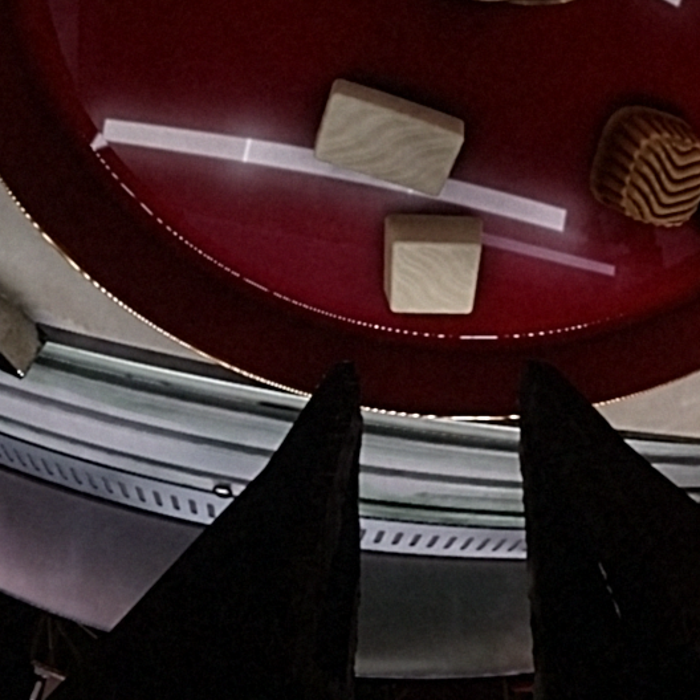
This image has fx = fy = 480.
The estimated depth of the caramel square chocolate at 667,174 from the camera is 9.5 centimeters.
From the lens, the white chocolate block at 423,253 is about 12.4 centimeters away.
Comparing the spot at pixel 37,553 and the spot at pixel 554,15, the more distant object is the spot at pixel 37,553.
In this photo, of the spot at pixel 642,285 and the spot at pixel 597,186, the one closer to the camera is the spot at pixel 597,186.
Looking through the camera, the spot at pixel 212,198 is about 13.1 centimeters away.
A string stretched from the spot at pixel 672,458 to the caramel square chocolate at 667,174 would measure 19.7 centimeters.
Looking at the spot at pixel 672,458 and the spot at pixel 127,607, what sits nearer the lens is the spot at pixel 672,458.
